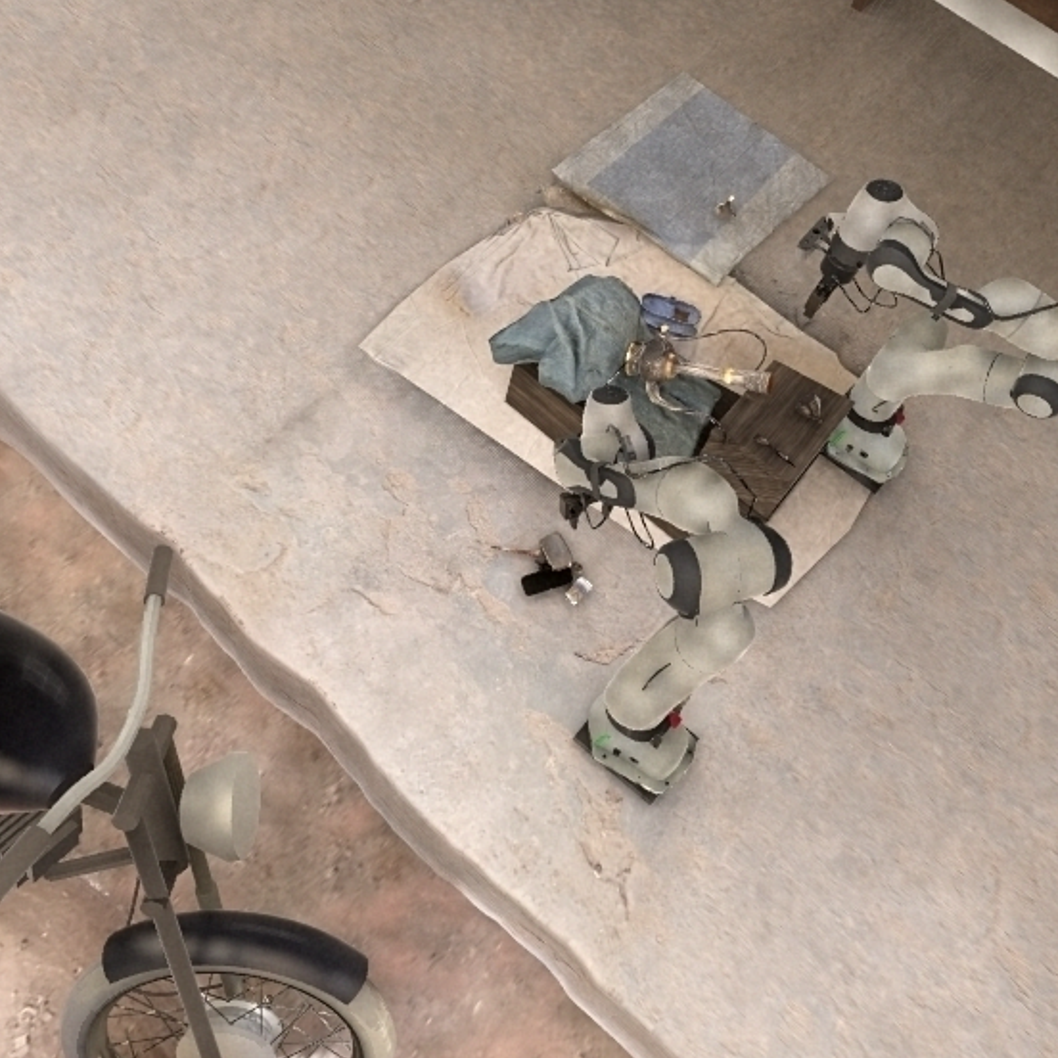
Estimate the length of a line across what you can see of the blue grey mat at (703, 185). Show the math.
Real span ≈ 54.7 cm
Endpoints: (616, 122), (770, 233)
Span in the image = √((770 - 616)² + (233 - 122)²) = 190 px
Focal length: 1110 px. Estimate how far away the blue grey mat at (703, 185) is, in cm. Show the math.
Depth = focal length × real span / span in the image = 1110 × 54.7 / 190 = 319.6 cm
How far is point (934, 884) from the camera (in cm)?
220.2
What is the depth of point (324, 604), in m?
2.251
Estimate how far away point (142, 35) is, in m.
2.976
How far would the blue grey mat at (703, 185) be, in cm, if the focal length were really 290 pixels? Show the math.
Depth = focal length × real span / span in the image = 290 × 54.7 / 190 = 83.5 cm
